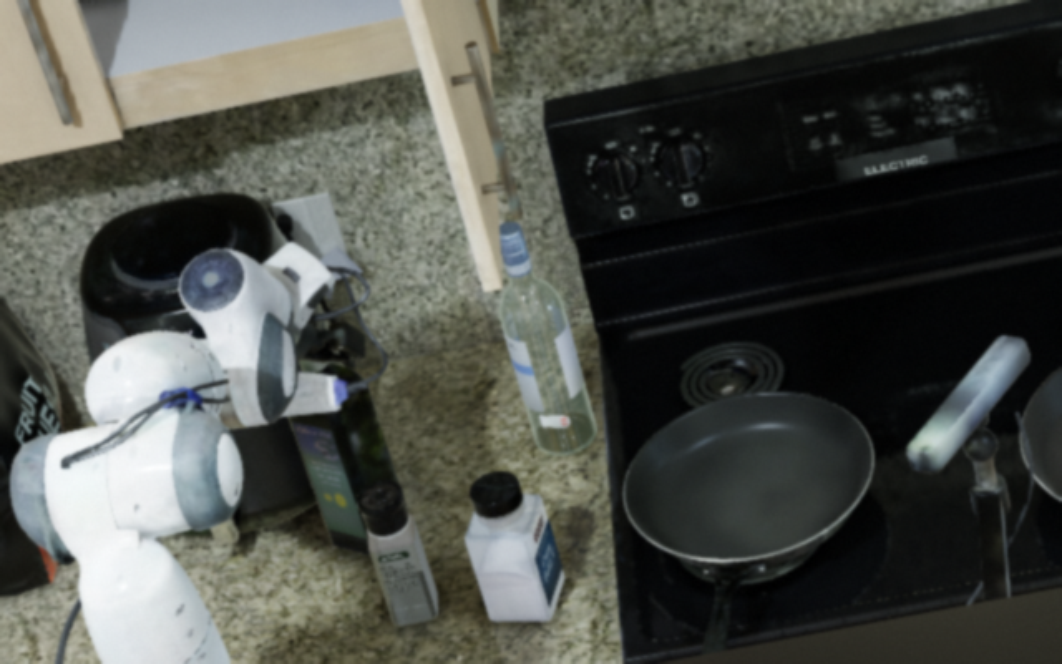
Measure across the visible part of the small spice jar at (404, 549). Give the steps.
True size ≈ 6.0 cm
Opposite edges: (372, 560), (422, 544)
Size in pixels = √((422 - 372)² + (560 - 544)²) = 52 px
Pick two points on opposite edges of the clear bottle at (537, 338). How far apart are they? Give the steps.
True size ≈ 7.4 cm
Opposite edges: (508, 347), (570, 329)
Size in pixels = √((570 - 508)² + (347 - 329)²) = 65 px
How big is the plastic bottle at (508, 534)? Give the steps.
True size ≈ 17.6 cm
Opposite edges: (490, 473), (533, 620)
Size in pixels = √((533 - 490)² + (620 - 473)²) = 153 px
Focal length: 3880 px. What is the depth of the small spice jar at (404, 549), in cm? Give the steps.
Depth = focal length · true size / size in pixels = 3880 · 6.0 / 52 = 447.7 cm
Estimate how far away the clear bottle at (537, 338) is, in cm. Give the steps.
Depth = focal length · true size / size in pixels = 3880 · 7.4 / 65 = 441.7 cm
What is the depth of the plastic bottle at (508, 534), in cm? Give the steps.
Depth = focal length · true size / size in pixels = 3880 · 17.6 / 153 = 446.3 cm
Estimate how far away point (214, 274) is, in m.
3.943
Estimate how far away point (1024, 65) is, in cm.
434.3
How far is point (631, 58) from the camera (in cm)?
441.6
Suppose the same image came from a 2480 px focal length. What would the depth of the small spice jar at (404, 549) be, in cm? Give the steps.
Depth = focal length · true size / size in pixels = 2480 · 6.0 / 52 = 286.2 cm
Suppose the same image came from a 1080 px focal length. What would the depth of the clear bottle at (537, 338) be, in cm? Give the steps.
Depth = focal length · true size / size in pixels = 1080 · 7.4 / 65 = 123.0 cm
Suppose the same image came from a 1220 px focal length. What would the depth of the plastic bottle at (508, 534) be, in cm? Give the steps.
Depth = focal length · true size / size in pixels = 1220 · 17.6 / 153 = 140.3 cm
